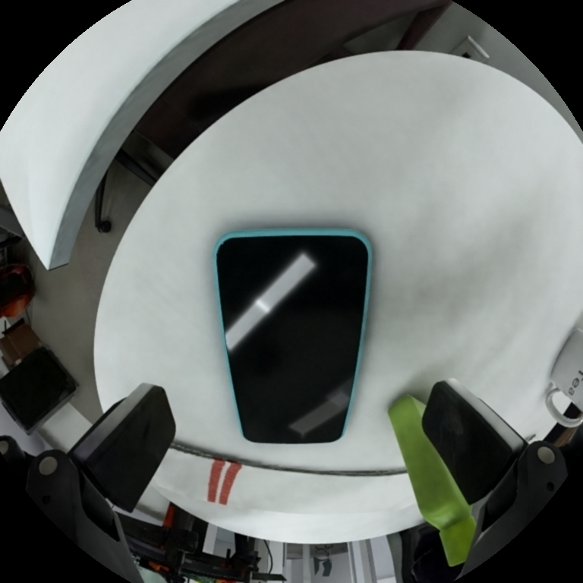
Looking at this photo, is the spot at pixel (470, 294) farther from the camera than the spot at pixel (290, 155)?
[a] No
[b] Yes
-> b
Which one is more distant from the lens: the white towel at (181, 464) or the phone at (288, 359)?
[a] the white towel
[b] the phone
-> a
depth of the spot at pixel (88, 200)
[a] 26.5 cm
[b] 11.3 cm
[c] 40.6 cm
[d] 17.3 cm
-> b
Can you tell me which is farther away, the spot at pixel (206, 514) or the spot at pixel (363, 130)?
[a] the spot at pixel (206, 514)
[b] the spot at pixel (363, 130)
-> a
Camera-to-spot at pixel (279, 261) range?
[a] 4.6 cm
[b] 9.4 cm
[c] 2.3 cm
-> b
